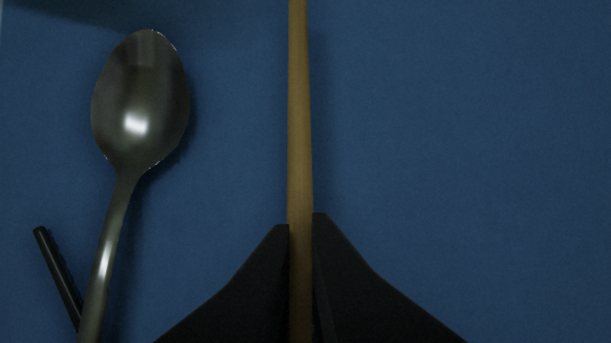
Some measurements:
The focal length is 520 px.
Operator: Which way, and how far, should the hand shift sideways to be centered on the black chopstick at x=66, y=295? Measure in m. Just the number. Positive means right.
Robot: -0.062
Operator: I want to know the distance between the gripper fingertips and the silver spoon. Measure in m. Just the number.
Robot: 0.068
Operator: What distance along the pointing axis separates the jaws from the black chopstick at x=66, y=295? Measure in m. Just the number.
Robot: 0.014
